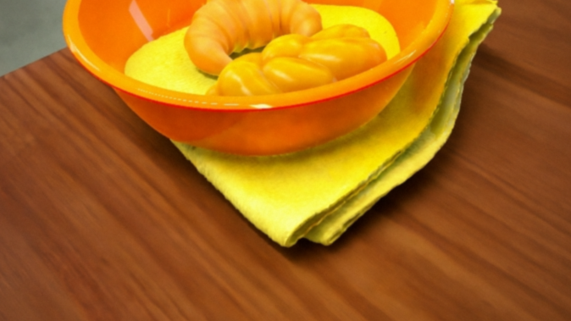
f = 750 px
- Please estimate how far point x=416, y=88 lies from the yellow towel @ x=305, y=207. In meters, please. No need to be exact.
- 0.09 meters
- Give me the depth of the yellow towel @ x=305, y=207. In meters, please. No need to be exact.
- 0.27 meters
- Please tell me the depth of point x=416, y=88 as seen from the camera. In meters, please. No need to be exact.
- 0.32 meters
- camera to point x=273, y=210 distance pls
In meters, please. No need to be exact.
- 0.27 meters
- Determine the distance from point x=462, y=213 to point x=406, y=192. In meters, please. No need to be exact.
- 0.02 meters
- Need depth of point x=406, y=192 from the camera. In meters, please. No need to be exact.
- 0.30 meters
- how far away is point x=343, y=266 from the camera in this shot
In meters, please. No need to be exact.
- 0.27 meters
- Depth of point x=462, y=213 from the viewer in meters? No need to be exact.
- 0.29 meters
